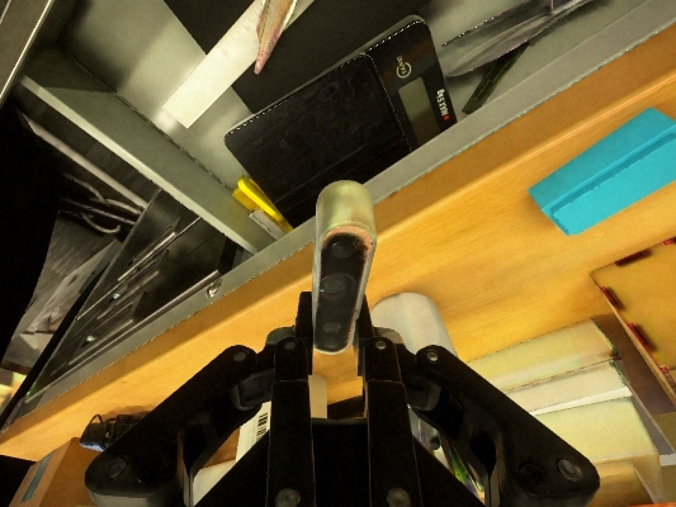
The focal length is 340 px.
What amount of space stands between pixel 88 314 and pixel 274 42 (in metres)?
0.703

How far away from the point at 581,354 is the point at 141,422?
337mm

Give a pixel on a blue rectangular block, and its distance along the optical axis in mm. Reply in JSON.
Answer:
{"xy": [609, 184], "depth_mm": 177}

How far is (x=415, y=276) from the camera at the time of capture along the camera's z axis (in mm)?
261

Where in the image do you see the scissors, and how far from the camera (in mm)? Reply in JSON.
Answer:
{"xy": [274, 19], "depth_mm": 237}

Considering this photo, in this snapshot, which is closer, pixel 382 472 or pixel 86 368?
pixel 382 472

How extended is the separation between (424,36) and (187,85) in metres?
0.192

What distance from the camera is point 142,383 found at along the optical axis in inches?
15.15

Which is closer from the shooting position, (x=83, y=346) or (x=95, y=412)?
(x=95, y=412)

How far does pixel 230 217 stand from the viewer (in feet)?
1.159

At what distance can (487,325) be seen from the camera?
0.310 metres

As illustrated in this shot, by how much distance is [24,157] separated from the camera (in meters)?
1.104

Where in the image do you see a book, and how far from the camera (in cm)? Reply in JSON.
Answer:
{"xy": [572, 339], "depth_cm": 30.6}

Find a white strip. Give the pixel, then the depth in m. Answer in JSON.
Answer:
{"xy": [213, 77], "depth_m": 0.268}

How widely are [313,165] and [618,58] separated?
227mm

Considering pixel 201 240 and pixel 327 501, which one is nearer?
pixel 327 501

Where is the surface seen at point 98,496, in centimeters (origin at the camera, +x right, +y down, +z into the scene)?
(-5.9, 5.9, 8.0)

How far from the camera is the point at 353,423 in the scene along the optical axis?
103 mm

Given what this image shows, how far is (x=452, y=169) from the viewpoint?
8.84 inches

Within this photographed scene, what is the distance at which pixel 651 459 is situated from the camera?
269mm

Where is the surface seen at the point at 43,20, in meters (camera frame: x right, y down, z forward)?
(-0.183, -0.145, 0.201)
